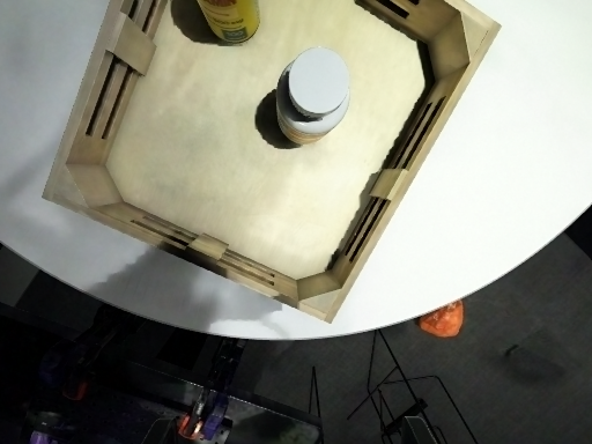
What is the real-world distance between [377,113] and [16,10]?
358 mm

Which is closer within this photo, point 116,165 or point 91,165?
point 91,165

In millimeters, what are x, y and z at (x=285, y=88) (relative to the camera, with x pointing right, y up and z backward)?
(-8, 98, -187)

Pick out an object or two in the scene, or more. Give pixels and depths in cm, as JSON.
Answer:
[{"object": "white cylinder", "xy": [324, 75], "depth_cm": 16.4}]

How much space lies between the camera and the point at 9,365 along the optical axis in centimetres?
39.4

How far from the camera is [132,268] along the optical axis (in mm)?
289

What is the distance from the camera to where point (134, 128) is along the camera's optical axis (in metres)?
0.258

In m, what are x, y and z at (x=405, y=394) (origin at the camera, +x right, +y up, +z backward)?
(0.709, -1.122, -1.648)

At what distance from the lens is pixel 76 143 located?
21.5 centimetres

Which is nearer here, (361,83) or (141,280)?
(361,83)

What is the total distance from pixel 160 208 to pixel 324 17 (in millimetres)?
257

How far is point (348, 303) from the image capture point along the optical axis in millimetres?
313

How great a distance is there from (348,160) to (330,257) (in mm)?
112

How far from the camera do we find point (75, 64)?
24.8cm

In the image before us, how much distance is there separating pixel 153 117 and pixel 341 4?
218 mm

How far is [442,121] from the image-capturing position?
22.4 cm

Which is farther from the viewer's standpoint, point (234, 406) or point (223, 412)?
point (234, 406)

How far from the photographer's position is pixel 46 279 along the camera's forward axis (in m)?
1.415
